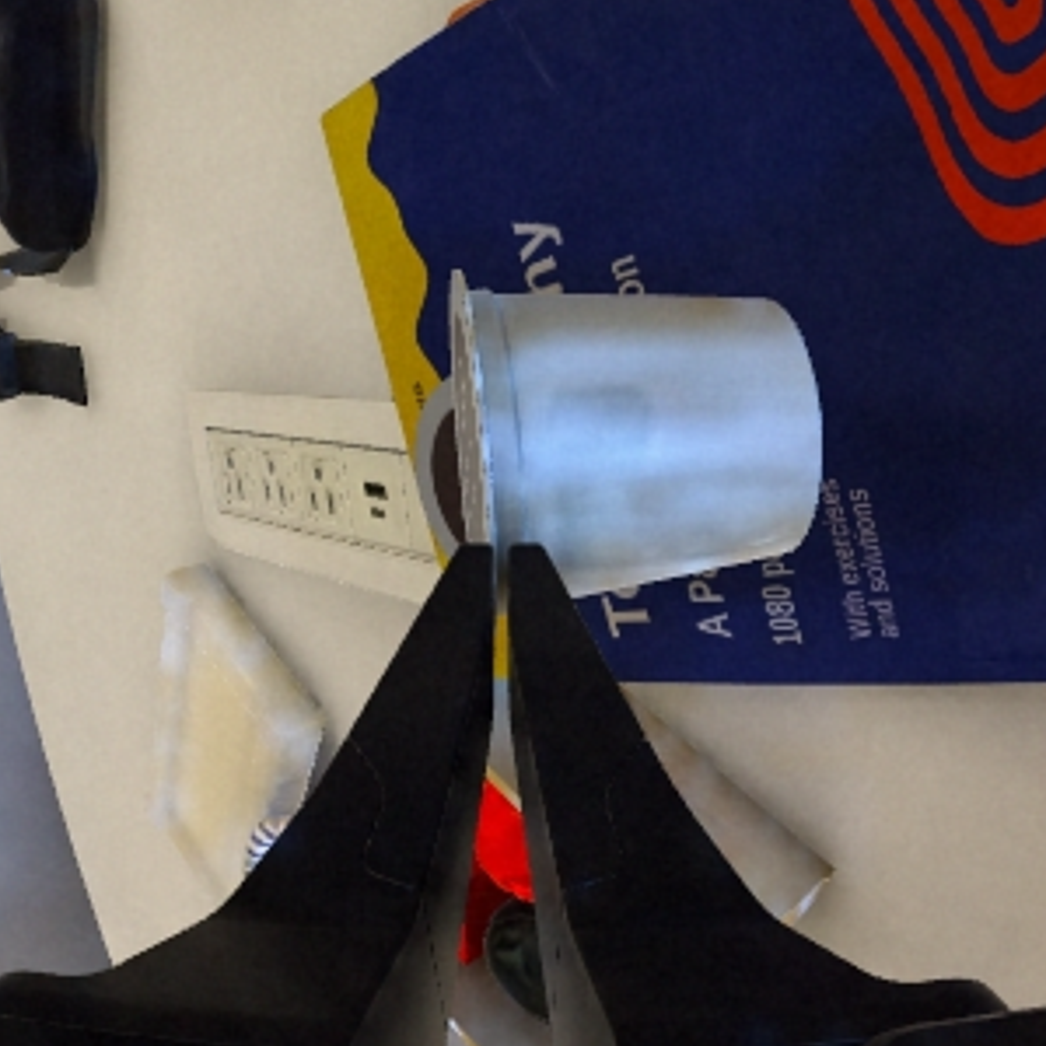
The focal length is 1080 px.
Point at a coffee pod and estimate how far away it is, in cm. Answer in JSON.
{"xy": [578, 386], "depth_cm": 12.9}
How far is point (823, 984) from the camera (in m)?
0.065
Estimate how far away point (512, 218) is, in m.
0.269
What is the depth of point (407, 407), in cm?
32.1
